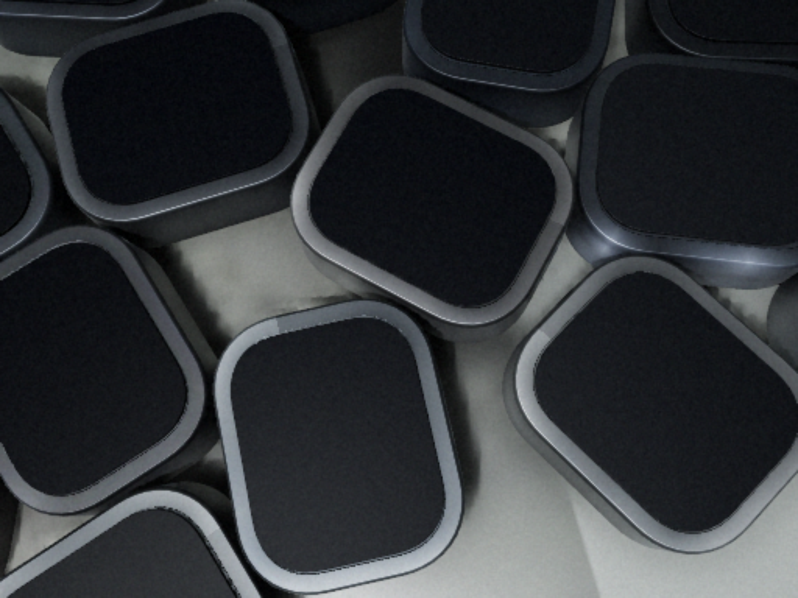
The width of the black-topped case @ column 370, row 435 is 5 cm.
